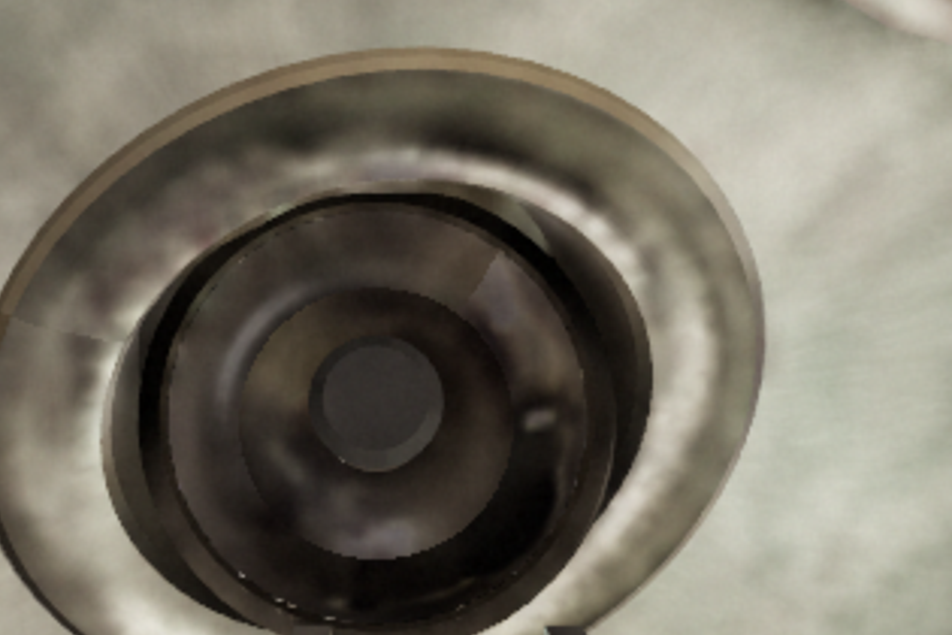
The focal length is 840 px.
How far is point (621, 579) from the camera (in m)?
0.125
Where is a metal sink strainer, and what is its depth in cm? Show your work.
Location: (333, 367)
Opposite edges: (139, 424), (615, 424)
Size in pixels = 615 − 139 = 476 px
Actual size ≈ 6.4 cm
Depth = focal length × actual size / size in pixels = 840 × 6.4 / 476 = 11.3 cm
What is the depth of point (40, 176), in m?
0.080
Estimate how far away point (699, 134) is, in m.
0.090
